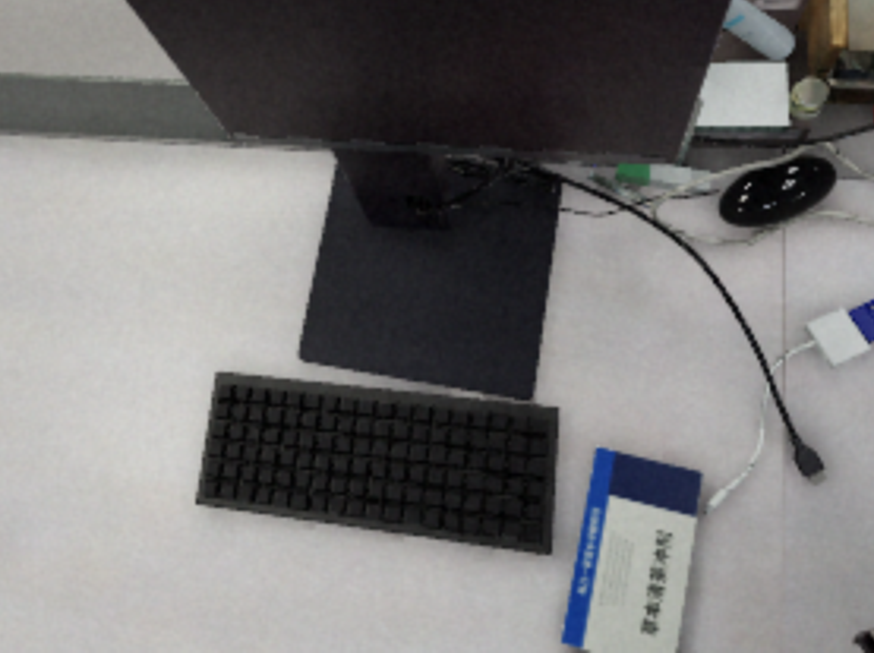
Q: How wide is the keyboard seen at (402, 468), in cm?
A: Approx. 13.6 cm.
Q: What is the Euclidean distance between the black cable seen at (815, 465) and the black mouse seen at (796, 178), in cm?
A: Approx. 27.3 cm.
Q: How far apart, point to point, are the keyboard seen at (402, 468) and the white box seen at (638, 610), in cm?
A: Approx. 24.7 cm.
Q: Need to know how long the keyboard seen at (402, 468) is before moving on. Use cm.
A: Approx. 35.6 cm.
